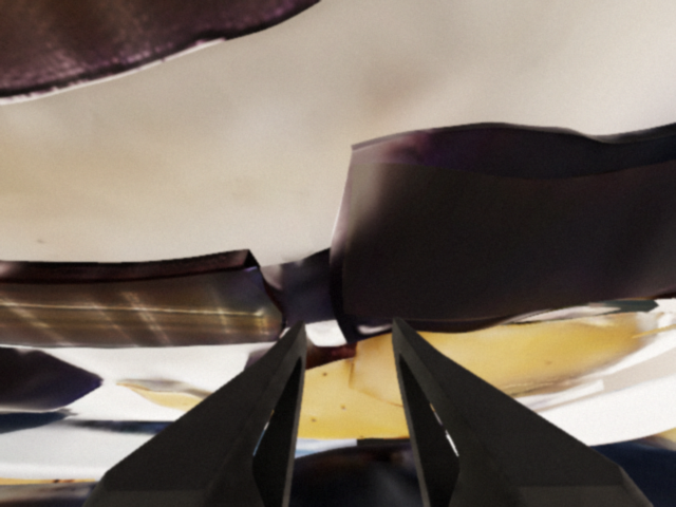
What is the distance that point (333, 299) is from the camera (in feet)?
0.62

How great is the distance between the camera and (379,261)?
0.17 m

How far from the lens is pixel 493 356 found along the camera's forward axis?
0.702 ft

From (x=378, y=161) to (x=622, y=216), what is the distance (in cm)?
15.8

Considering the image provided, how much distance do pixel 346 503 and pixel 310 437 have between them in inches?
3.74

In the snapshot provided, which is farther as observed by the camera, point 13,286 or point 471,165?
point 13,286

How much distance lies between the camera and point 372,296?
180mm

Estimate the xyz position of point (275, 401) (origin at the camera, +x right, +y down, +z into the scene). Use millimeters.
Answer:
(-17, 41, 69)

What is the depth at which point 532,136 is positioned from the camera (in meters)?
0.14

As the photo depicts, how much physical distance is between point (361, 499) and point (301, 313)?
258 millimetres

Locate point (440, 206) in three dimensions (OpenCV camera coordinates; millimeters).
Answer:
(62, -28, 151)

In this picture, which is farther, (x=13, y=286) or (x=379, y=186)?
(x=13, y=286)

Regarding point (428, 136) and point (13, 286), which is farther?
point (13, 286)

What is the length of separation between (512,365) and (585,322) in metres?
0.06

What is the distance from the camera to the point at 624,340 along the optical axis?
0.19 metres

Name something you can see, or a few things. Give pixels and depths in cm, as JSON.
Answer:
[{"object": "tan scrap", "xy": [170, 397], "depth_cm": 41.7}]

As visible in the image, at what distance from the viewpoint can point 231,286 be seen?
0.672ft

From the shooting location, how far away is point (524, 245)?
0.17 m
